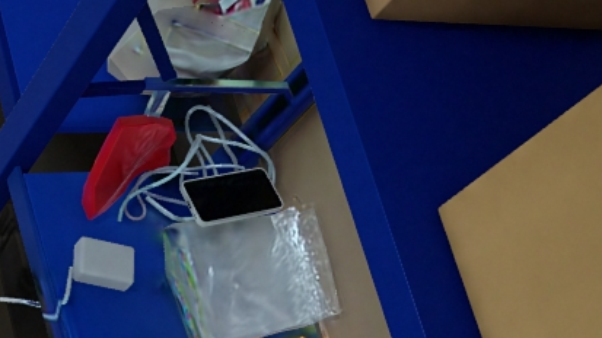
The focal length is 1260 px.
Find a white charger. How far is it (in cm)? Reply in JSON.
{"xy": [115, 262], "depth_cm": 180.3}
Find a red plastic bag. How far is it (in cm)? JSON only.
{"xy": [126, 142], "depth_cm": 181.9}
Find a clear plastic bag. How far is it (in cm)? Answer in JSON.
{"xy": [249, 264], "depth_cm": 192.4}
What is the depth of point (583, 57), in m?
1.360
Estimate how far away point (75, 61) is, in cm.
160.2
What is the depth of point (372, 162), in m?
1.166
